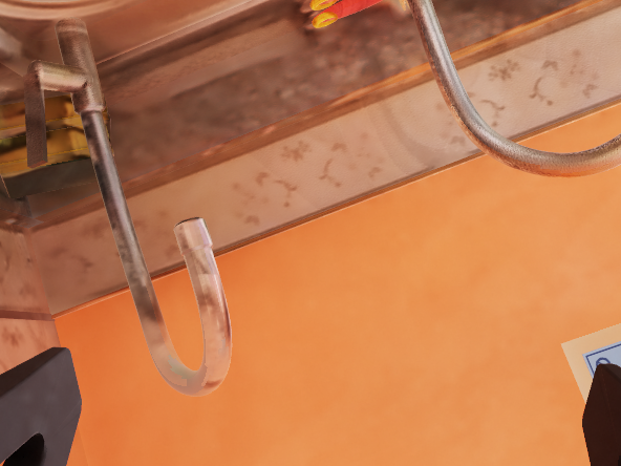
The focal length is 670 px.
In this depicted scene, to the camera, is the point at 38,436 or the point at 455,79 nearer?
the point at 38,436

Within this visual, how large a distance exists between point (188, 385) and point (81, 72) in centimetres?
28.6

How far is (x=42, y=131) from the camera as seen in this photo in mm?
532

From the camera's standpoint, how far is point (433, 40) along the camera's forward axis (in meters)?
0.540

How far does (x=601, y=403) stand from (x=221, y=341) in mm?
342

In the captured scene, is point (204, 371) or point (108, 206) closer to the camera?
point (204, 371)

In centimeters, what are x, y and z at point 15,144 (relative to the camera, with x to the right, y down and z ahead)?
(-27.7, -8.3, 63.3)

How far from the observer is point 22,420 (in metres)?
0.099

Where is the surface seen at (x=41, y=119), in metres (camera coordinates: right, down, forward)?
(-0.213, -0.090, 0.535)

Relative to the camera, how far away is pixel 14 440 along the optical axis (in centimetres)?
9.7

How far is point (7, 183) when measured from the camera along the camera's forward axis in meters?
0.643

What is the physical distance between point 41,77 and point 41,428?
1.649 ft

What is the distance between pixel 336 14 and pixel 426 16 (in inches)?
5.85

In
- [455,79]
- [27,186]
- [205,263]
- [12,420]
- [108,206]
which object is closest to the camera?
[12,420]

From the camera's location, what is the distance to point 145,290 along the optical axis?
0.550 meters

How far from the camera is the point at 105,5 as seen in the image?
0.599 meters

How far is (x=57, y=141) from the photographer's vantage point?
64.5cm
